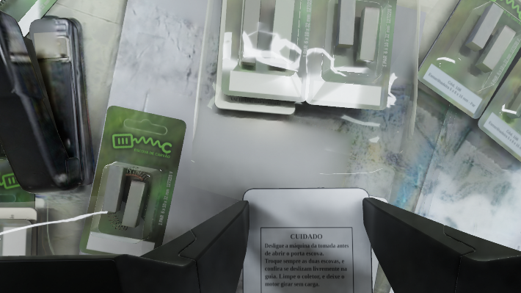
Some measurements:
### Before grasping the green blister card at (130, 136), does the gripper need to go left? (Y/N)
Y

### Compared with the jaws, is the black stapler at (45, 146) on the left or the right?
left

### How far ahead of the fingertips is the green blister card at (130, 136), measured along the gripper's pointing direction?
0.069 m

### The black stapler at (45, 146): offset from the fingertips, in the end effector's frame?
0.147 m to the left, 0.019 m up, 0.038 m forward

